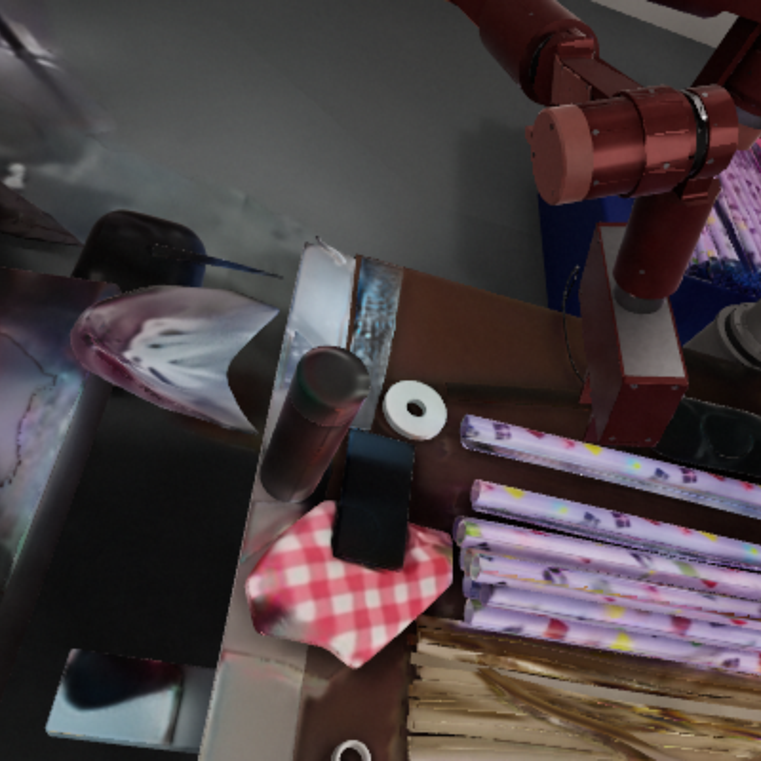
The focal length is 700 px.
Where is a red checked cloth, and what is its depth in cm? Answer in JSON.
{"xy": [295, 605], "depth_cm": 65.1}
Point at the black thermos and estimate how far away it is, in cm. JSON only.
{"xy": [307, 442], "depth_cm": 64.2}
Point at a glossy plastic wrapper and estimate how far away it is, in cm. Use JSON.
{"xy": [156, 324], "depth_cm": 93.2}
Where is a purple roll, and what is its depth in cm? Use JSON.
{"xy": [605, 520], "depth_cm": 82.5}
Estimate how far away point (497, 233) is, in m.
2.342
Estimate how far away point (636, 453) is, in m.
0.939
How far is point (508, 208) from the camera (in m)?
2.435
